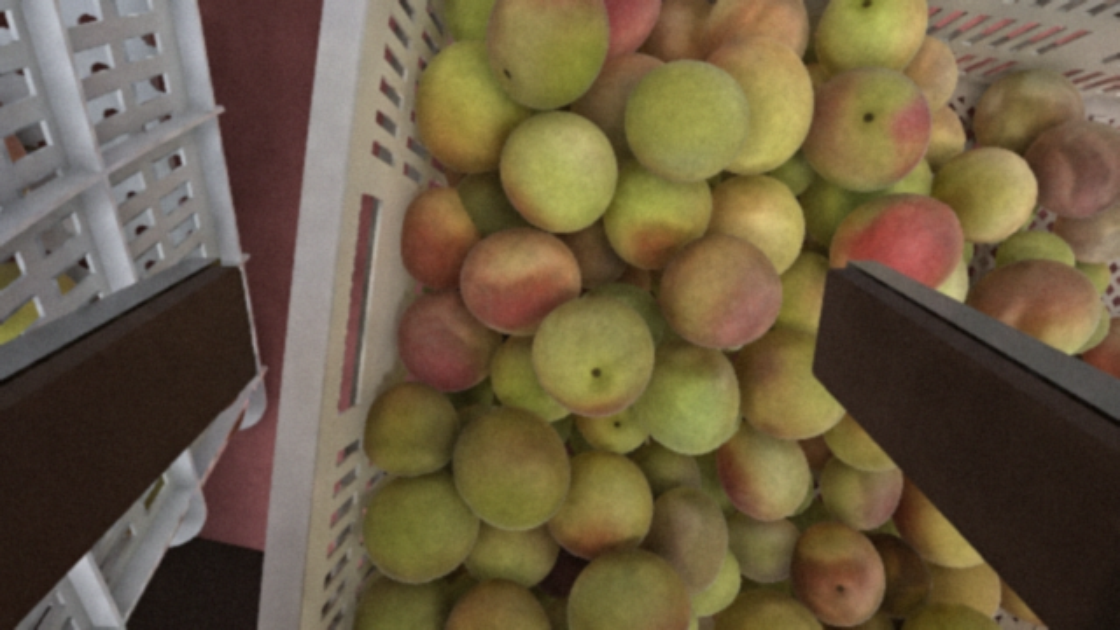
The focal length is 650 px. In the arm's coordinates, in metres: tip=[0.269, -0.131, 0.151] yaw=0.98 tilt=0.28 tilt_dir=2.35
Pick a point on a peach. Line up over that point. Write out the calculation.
Peach: at (573, 161)
Where the gripper would land: (511, 284)
Gap right in the image ~ 0.026 m
Gap up in the image ~ 0.054 m
Image right, in the arm's axes = (cos(yaw), sin(yaw)) = (cos(0.98), sin(0.98)) = (0.557, 0.830)
Image up, in the arm's axes = (-sin(yaw), cos(yaw)) = (-0.830, 0.557)
Move = gap right * image right + gap up * image up = 0.026 * (0.557, 0.830) + 0.054 * (-0.830, 0.557) = (-0.030, 0.052) m
Target = tip + move = (0.269, -0.131) + (-0.030, 0.052) = (0.239, -0.079) m
Length of the move = sqrt((-0.030)**2 + 0.052**2) = 0.060 m
Lined up to begin with (within 0.02 m)? 0.060 >= 0.02, so no
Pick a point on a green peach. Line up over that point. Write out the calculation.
Green peach: at (667, 132)
Where the gripper would land: (511, 284)
Gap right in the image ~ 0.065 m
Gap up in the image ~ 0.065 m
Image right, in the arm's axes = (cos(yaw), sin(yaw)) = (cos(0.98), sin(0.98)) = (0.557, 0.830)
Image up, in the arm's axes = (-sin(yaw), cos(yaw)) = (-0.830, 0.557)
Move = gap right * image right + gap up * image up = 0.065 * (0.557, 0.830) + 0.065 * (-0.830, 0.557) = (-0.018, 0.090) m
Target = tip + move = (0.269, -0.131) + (-0.018, 0.090) = (0.251, -0.041) m
Length of the move = sqrt((-0.018)**2 + 0.090**2) = 0.092 m
Lined up to begin with (within 0.02 m)? 0.092 >= 0.02, so no
